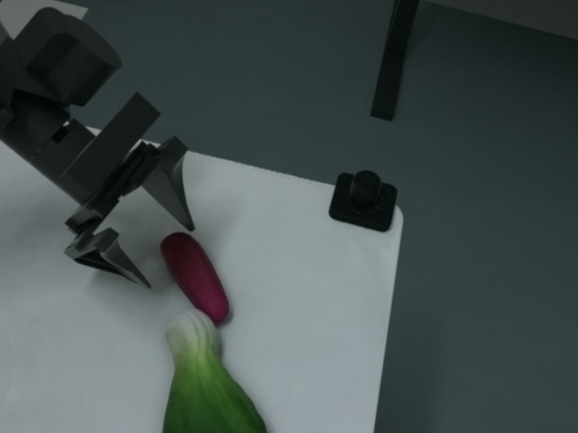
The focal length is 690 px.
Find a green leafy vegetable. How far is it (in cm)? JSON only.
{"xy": [204, 425], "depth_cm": 59.8}
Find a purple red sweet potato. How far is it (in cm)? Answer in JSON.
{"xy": [212, 301], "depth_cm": 69.0}
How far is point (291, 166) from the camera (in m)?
1.930
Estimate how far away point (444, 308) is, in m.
1.736
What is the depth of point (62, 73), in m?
0.555
